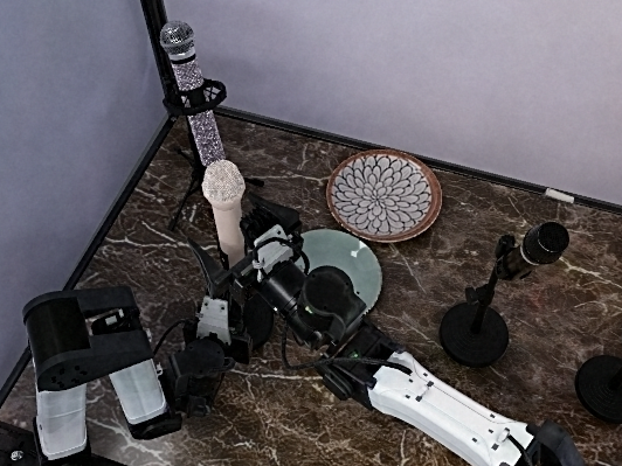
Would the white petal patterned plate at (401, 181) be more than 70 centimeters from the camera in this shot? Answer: Yes.
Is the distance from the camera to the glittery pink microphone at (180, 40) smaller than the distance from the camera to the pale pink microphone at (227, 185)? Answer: No.
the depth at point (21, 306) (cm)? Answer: About 123 centimeters from the camera.
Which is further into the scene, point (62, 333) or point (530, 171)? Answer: Point (530, 171) is further away.
